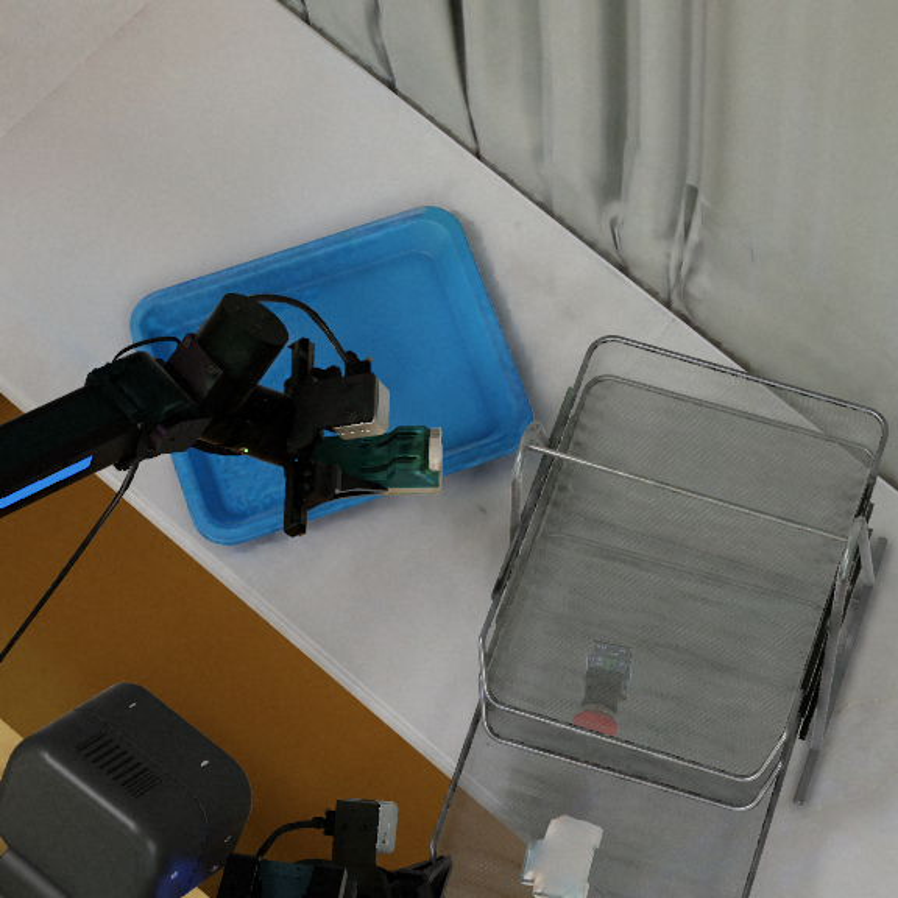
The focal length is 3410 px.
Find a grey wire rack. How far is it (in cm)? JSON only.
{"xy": [725, 571], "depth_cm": 283.9}
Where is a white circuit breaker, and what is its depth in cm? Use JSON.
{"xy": [557, 878], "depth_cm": 281.4}
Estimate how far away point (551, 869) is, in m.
2.817
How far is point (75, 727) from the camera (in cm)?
247.8
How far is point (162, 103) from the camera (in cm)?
320.8
